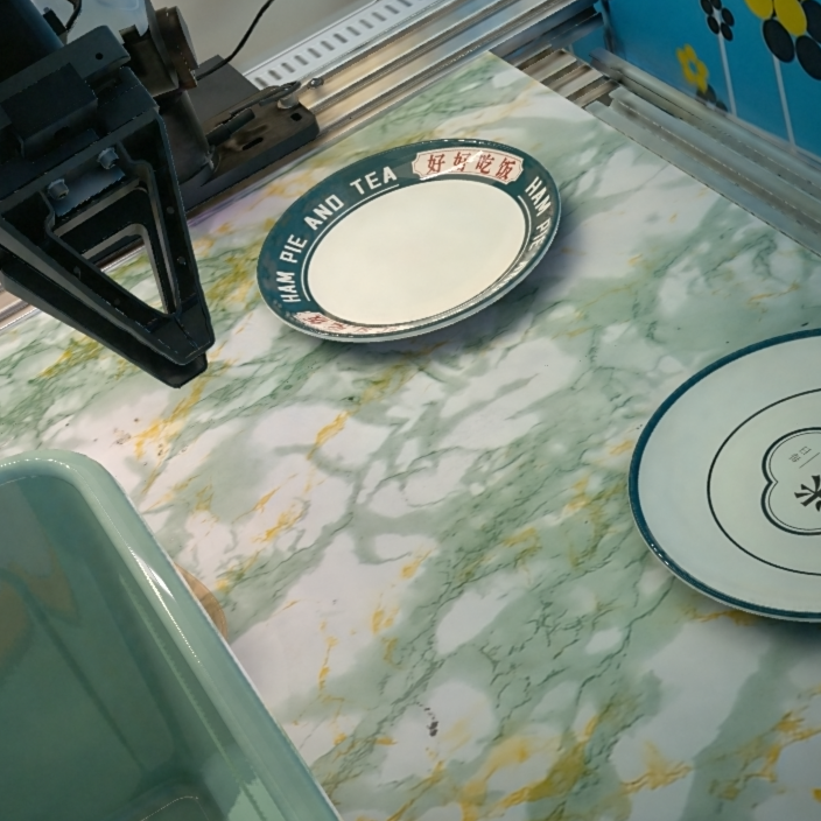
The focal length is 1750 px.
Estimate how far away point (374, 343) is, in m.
0.983
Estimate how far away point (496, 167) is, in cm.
104.8
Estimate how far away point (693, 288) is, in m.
0.932
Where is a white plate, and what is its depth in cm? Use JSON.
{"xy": [436, 200], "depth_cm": 105.5}
